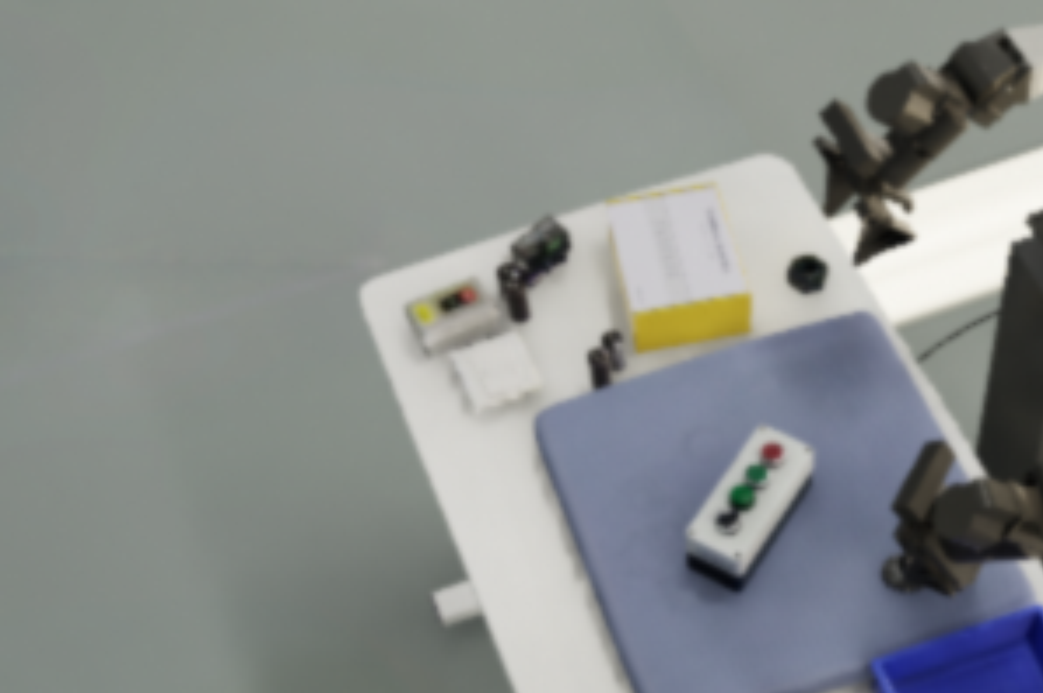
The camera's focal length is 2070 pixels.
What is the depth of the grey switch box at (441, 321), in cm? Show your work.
Actual size ≈ 10.7 cm
Opposite edges: (413, 333), (493, 301)
Size in the image = √((493 − 413)² + (333 − 301)²) = 86 px
Distance from the camera = focal length × actual size ÷ size in the image = 2070 × 10.7 ÷ 86 = 257.5 cm
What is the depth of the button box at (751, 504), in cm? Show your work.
Actual size ≈ 18.3 cm
Opposite edges: (703, 577), (794, 441)
Size in the image = √((794 − 703)² + (577 − 441)²) = 164 px
Distance from the camera = focal length × actual size ÷ size in the image = 2070 × 18.3 ÷ 164 = 231.0 cm
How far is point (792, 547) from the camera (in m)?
2.314
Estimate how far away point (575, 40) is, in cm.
392.1
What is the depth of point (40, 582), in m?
3.269
